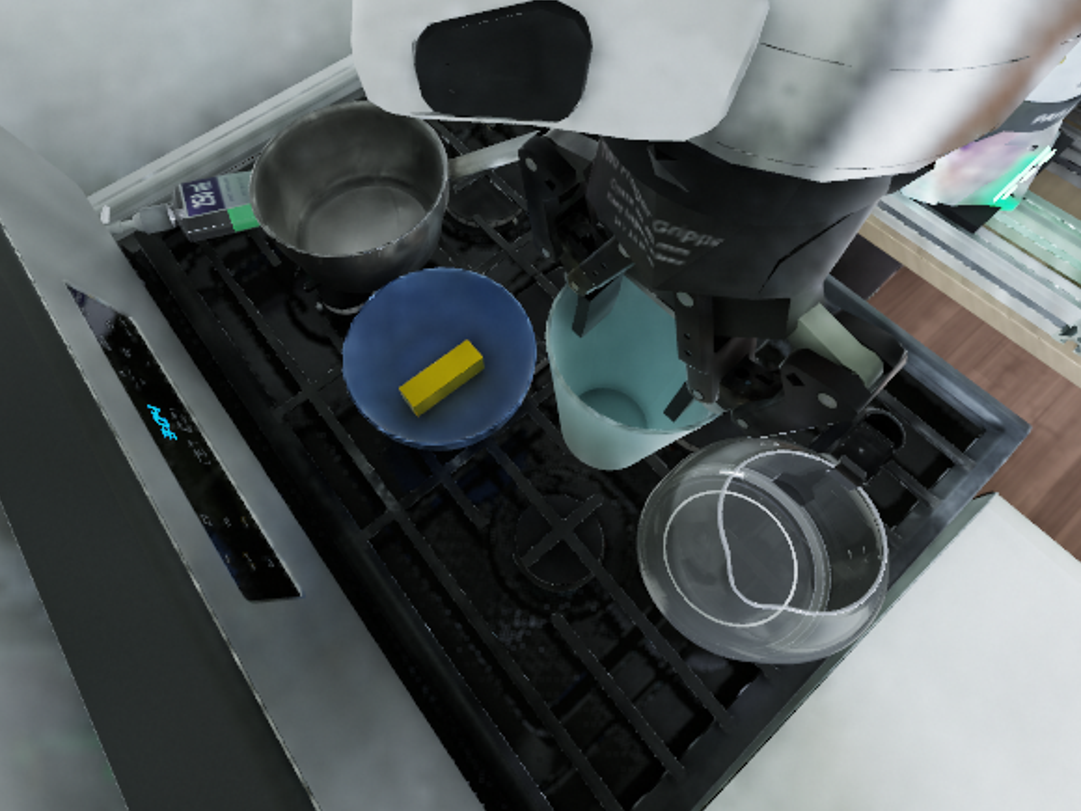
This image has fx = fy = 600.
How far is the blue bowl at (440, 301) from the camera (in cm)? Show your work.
True size: about 16.9 cm
Opposite edges: (354, 315), (523, 400)
Size in the image = sqrt((523 - 354)^2 + (400 - 315)^2) = 189 px
Depth = focal length * true size / size in the image = 600 * 16.9 / 189 = 53.7 cm
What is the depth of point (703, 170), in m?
0.121
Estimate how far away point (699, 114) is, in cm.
10.0
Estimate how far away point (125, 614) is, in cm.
26.7
